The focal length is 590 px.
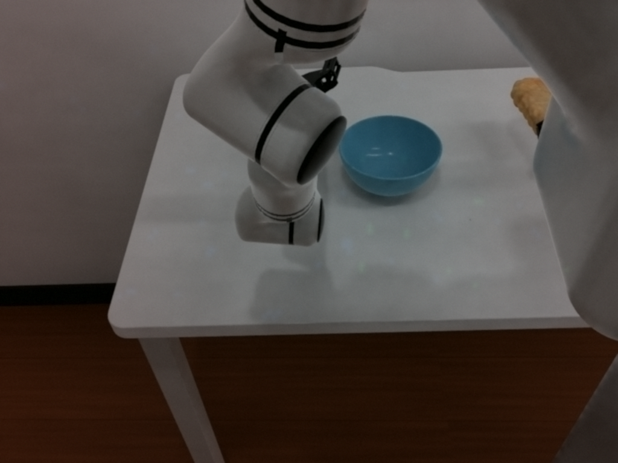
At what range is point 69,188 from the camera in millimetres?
1408

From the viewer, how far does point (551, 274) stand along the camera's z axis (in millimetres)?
782

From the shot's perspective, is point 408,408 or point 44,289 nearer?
point 408,408

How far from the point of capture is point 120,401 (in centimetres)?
150.0

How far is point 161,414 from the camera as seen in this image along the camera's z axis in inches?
57.91

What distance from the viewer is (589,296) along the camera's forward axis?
34.5 centimetres

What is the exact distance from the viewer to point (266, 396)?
1491 mm

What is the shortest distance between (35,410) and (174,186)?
0.898 meters

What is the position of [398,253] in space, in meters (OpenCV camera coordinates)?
(0.123, 0.030, 0.819)

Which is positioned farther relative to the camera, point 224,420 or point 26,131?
point 224,420

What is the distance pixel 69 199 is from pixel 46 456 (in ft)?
2.008

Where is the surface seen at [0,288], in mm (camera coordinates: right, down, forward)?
(-868, 160, 1671)

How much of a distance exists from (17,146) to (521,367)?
1.316 meters

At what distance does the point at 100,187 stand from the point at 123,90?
289 millimetres

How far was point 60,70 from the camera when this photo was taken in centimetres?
117.9

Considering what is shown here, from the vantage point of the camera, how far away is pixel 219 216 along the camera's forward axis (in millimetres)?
885

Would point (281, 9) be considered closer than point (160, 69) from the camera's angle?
Yes
